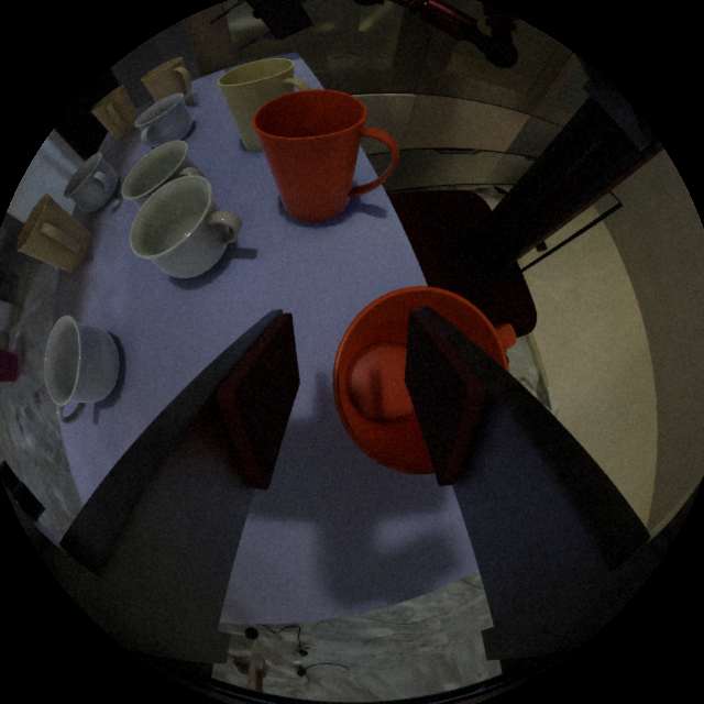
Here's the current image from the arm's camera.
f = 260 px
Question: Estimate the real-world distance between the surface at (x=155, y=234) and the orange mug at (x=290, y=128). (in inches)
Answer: 6.2

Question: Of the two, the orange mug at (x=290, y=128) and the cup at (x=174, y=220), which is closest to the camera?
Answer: orange mug

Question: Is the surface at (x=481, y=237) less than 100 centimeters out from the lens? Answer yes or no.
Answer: yes

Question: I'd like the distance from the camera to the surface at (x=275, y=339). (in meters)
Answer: 0.055

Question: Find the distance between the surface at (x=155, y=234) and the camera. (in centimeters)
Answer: 17.5

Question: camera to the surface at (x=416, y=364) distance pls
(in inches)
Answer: 2.5

